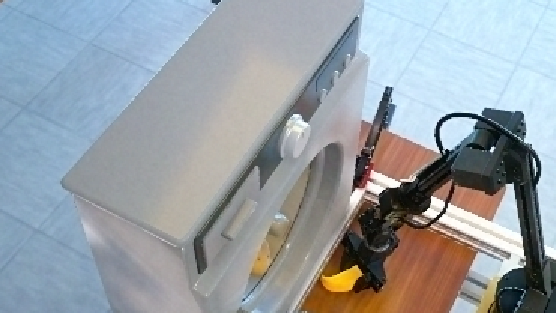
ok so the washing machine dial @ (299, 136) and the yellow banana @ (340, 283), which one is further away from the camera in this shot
the yellow banana
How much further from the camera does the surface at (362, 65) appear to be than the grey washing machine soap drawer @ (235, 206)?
192 mm
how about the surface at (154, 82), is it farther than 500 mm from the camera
yes
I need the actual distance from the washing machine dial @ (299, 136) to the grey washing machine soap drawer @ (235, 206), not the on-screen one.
109 mm
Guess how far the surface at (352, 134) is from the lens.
1092 mm
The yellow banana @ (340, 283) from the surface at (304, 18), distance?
475 mm
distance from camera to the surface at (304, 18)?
905 mm
